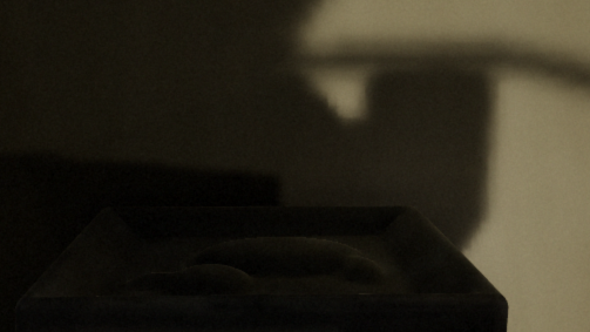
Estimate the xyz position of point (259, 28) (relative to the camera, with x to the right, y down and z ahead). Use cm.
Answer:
(-0.7, -2.6, 16.0)

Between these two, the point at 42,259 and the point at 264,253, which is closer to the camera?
the point at 264,253

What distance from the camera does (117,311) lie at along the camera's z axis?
8.8 cm

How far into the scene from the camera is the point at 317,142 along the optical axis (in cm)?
16.4

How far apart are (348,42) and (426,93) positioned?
18 mm

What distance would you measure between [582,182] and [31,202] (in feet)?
0.36

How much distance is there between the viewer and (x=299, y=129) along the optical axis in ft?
0.54

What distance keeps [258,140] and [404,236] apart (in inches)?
1.81

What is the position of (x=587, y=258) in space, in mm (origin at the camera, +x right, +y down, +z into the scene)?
(59, 19, 170)

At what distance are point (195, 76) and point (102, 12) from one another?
0.84 inches

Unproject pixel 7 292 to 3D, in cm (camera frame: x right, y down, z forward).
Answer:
(-5.9, 2.6, 16.6)

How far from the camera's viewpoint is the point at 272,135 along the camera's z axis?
0.536ft

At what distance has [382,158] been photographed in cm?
16.5

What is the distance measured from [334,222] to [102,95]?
55 mm

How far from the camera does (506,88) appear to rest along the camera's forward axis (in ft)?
0.54

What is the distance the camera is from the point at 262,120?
163mm

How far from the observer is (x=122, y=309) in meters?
0.09

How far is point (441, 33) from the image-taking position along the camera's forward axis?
16.2 cm

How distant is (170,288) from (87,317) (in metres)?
0.02
